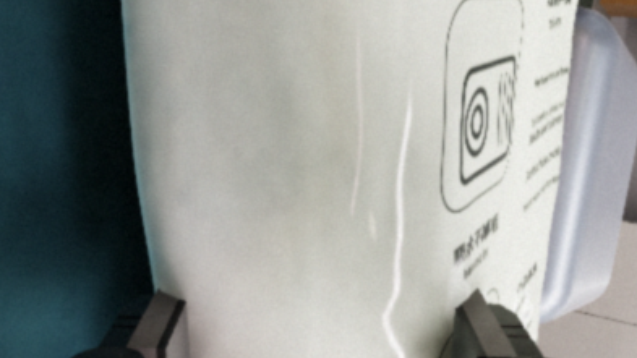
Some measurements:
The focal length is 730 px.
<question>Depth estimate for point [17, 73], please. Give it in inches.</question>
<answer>5.2</answer>
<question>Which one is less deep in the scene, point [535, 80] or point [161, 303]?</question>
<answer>point [161, 303]</answer>
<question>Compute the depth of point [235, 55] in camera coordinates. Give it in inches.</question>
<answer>4.5</answer>
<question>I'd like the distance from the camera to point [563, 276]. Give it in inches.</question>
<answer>18.2</answer>
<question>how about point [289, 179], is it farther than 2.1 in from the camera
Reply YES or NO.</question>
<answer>YES</answer>
